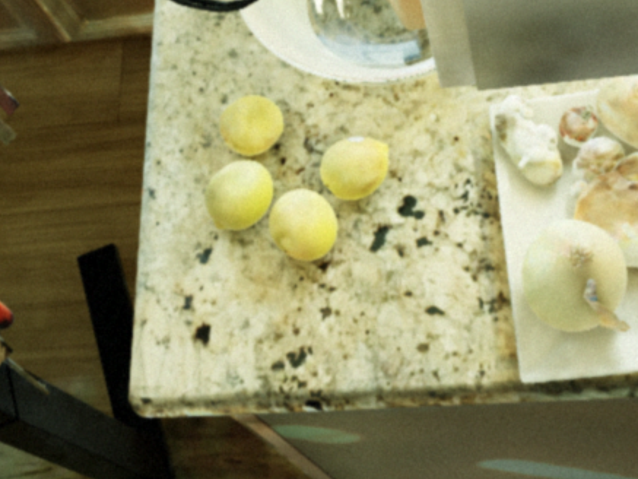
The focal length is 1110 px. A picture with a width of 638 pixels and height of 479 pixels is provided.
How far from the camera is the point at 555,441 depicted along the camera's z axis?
1.366m

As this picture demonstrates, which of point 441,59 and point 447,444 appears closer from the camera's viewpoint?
point 441,59

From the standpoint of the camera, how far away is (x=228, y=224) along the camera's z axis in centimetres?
104.5

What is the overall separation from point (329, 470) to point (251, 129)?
0.659 metres

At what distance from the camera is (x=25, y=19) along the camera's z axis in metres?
2.124

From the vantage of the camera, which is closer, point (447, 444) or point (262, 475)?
point (447, 444)

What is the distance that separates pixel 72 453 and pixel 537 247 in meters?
0.843

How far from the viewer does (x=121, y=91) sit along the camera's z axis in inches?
89.39

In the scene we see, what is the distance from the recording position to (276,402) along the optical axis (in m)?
1.014

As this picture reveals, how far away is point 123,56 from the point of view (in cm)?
230.1

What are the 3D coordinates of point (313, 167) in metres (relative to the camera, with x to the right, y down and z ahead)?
(-0.006, -0.071, 1.088)

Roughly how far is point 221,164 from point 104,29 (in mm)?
1132

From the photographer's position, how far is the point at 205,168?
1.113m

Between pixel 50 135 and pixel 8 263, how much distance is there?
281 mm

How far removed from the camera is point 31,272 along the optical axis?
7.095 feet

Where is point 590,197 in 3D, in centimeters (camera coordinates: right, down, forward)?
(23.5, -3.6, 95.5)

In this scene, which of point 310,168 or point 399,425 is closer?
point 310,168
